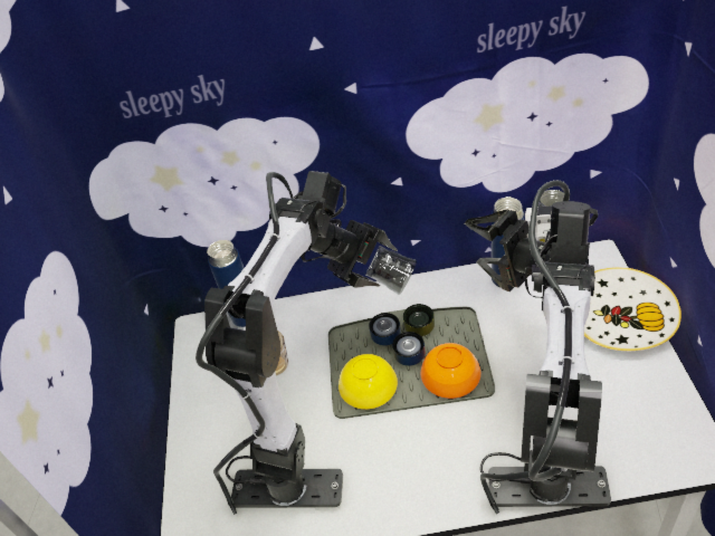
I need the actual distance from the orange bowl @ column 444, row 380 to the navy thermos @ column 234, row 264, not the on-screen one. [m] 0.48 m
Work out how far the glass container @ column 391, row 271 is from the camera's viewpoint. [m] 1.34 m
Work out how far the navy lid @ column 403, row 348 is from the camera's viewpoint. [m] 1.47 m
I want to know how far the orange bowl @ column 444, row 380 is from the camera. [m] 1.40 m
